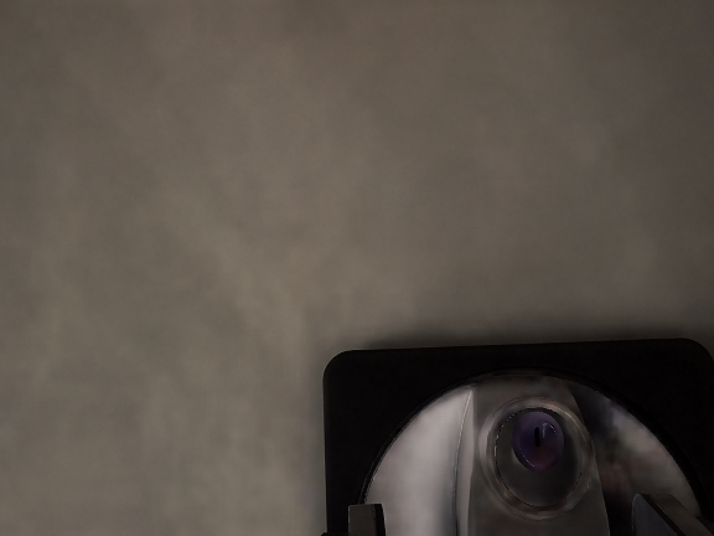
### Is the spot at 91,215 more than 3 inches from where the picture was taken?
yes

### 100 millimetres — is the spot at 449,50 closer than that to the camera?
no

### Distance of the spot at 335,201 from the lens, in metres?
Roughly 0.189 metres.

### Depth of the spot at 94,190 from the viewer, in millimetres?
191 millimetres, roughly.

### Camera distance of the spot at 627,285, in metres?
Maybe 0.183 metres.

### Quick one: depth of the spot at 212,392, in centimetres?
18.0 centimetres, roughly.

